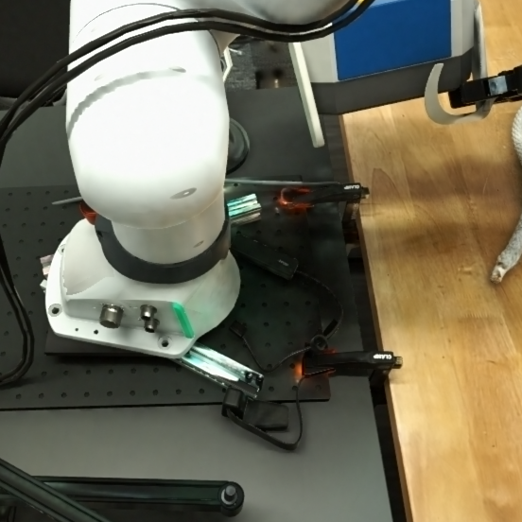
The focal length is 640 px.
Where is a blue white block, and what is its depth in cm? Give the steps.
Position in the image: (388, 68)
Edges: (296, 76), (485, 44)
Span in pixels = √((485 − 296)² + (76 − 44)²) = 192 px
Physical span ≈ 19.7 cm
Depth = focal length × physical span / span in pixels = 640 × 19.7 / 192 = 65.7 cm
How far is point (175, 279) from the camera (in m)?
0.61
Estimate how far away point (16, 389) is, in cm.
71.1
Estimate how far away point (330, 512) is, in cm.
63.3
